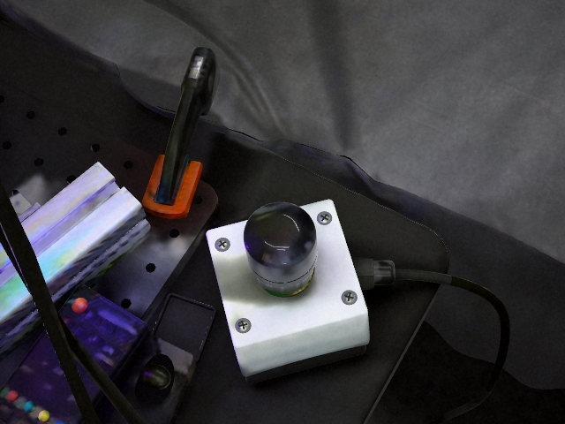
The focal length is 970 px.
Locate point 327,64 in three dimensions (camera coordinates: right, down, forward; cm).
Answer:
(3.0, -9.8, 64.7)

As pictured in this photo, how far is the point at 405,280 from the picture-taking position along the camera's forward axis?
0.57 metres

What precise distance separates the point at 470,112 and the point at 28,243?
426 millimetres

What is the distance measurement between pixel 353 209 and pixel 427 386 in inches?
28.98

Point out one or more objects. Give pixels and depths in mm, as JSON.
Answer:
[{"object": "emergency stop box", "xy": [300, 273], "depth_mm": 484}]

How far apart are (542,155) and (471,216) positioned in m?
0.06

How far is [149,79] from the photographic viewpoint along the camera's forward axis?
0.63 meters

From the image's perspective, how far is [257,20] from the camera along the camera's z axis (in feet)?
2.19

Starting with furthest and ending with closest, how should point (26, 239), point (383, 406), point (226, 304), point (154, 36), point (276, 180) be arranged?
1. point (383, 406)
2. point (154, 36)
3. point (276, 180)
4. point (226, 304)
5. point (26, 239)

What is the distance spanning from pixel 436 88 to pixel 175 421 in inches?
10.57

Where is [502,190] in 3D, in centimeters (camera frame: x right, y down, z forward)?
(13.5, -1.3, 59.8)

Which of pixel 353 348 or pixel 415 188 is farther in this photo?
pixel 415 188

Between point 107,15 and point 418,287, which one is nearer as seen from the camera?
point 418,287

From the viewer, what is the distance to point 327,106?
634 millimetres

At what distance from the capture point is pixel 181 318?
568mm

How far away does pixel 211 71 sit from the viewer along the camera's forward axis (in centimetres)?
60.4

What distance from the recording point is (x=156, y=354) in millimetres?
547

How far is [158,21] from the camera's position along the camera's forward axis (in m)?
0.65
